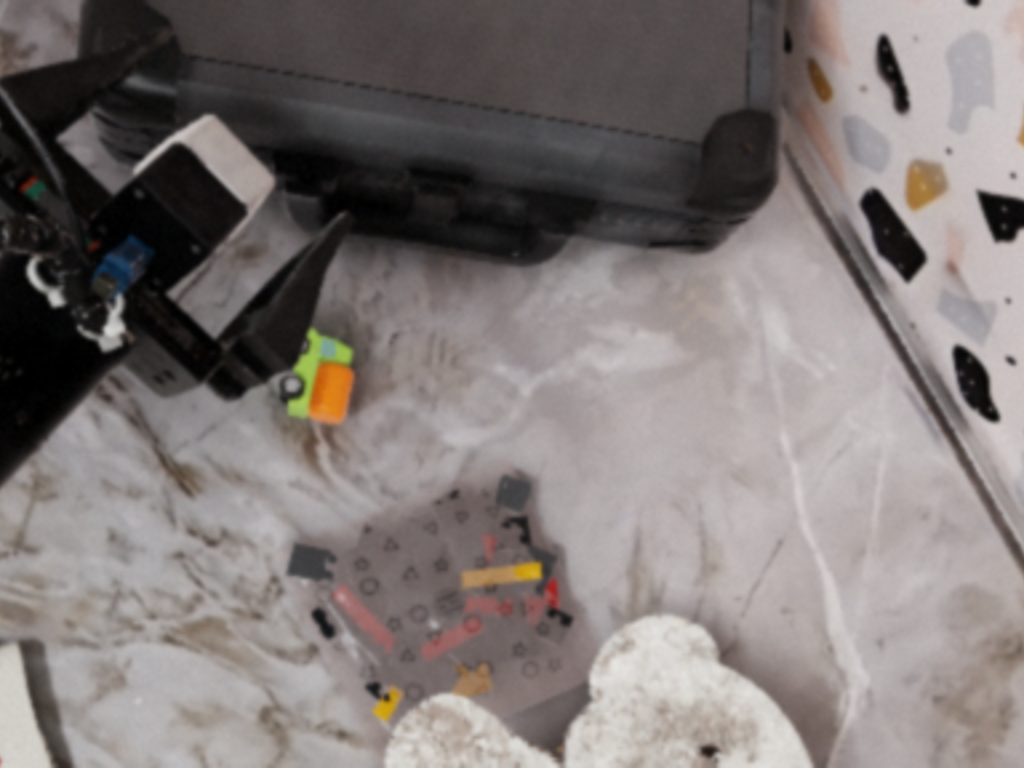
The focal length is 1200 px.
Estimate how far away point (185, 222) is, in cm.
35.1
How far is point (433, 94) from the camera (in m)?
0.56
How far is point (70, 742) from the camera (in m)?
0.56
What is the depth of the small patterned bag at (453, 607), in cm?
59.5
